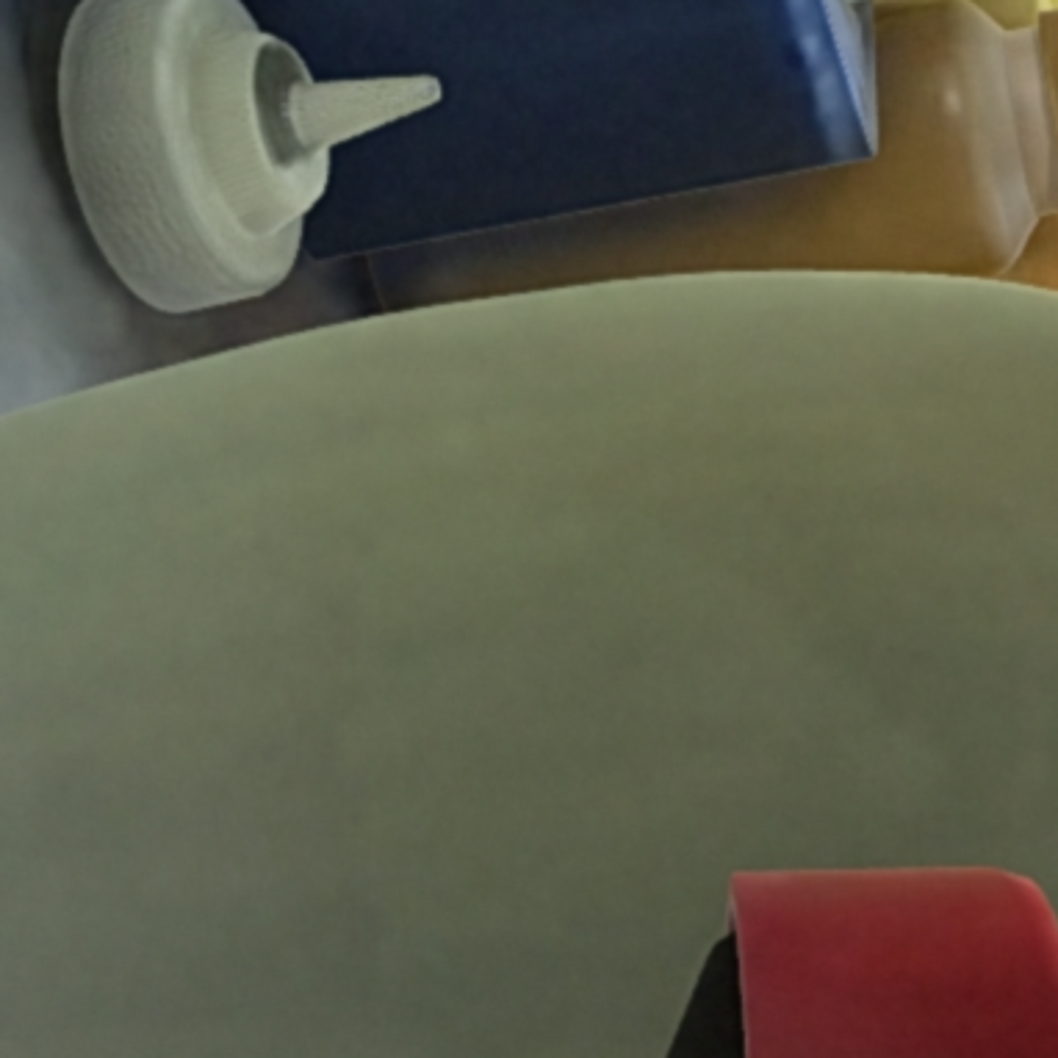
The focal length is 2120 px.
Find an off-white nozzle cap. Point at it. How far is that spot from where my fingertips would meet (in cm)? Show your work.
Where the fingertips would meet: pixel (898, 1019), depth ≈ 10.6 cm
Off-white nozzle cap: pixel (231, 114), depth ≈ 33.8 cm
Forward = object depth - fingertip depth = 33.8 - 10.6 = 23.2 cm
Right of the fingertips ≈ -9.1 cm
Down from the fingertips ≈ -6.8 cm
Total distance = √(forward² + right² + down²) = √(23.2² + (-9.1)² + (-6.8)²) = 25.8 cm
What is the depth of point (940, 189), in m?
0.42
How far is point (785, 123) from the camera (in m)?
0.39
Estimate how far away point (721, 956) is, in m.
0.10
